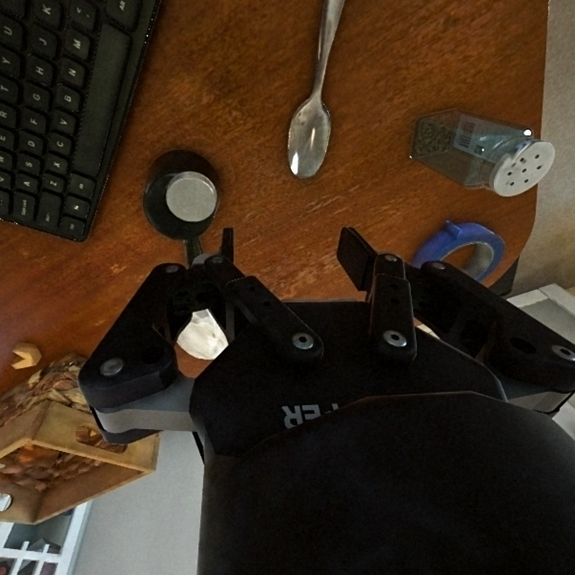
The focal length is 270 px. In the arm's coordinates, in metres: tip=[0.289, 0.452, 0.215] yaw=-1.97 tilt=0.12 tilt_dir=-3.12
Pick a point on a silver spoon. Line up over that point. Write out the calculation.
Silver spoon: pixel (303, 147)
Spot straight below the gripper: (259, 166)
Gap right in the picture ~ 0.041 m
Gap up in the picture ~ 0.021 m
Picture right, in the arm's axes = (cos(yaw), sin(yaw)) = (cos(-1.97), sin(-1.97)) = (-0.389, -0.921)
Picture up, in the arm's axes = (-sin(yaw), cos(yaw)) = (0.921, -0.389)
Move = gap right * picture right + gap up * picture up = 0.041 * (-0.389, -0.921) + 0.021 * (0.921, -0.389) = (0.003, -0.046) m
New position = tip + move = (0.289, 0.452) + (0.003, -0.046) = (0.292, 0.406) m
Distance to move = sqrt(0.003**2 + (-0.046)**2) = 0.046 m
Already lined up (within 0.02 m)? 0.046 >= 0.02, so no
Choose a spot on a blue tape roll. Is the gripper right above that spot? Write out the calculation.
Blue tape roll: pixel (483, 253)
Spot straight below the gripper: (259, 166)
Gap right in the picture ~ 0.305 m
Gap up in the picture ~ -0.111 m
Picture right, in the arm's axes = (cos(yaw), sin(yaw)) = (cos(-1.97), sin(-1.97)) = (-0.389, -0.921)
Picture up, in the arm's axes = (-sin(yaw), cos(yaw)) = (0.921, -0.389)
Move = gap right * picture right + gap up * picture up = 0.305 * (-0.389, -0.921) + (-0.111) * (0.921, -0.389) = (-0.221, -0.238) m
New position = tip + move = (0.289, 0.452) + (-0.221, -0.238) = (0.068, 0.214) m
Distance to move = sqrt((-0.221)**2 + (-0.238)**2) = 0.325 m
Lined up (within 0.02 m)? 0.325 >= 0.02, so no
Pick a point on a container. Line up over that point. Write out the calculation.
Container: pixel (506, 144)
Spot straight below the gripper: (259, 166)
Gap right in the picture ~ 0.162 m
Gap up in the picture ~ 0.046 m
Picture right, in the arm's axes = (cos(yaw), sin(yaw)) = (cos(-1.97), sin(-1.97)) = (-0.389, -0.921)
Picture up, in the arm's axes = (-sin(yaw), cos(yaw)) = (0.921, -0.389)
Move = gap right * picture right + gap up * picture up = 0.162 * (-0.389, -0.921) + 0.046 * (0.921, -0.389) = (-0.021, -0.167) m
New position = tip + move = (0.289, 0.452) + (-0.021, -0.167) = (0.268, 0.285) m
Distance to move = sqrt((-0.021)**2 + (-0.167)**2) = 0.168 m
Already lined up (within 0.02 m)? 0.168 >= 0.02, so no
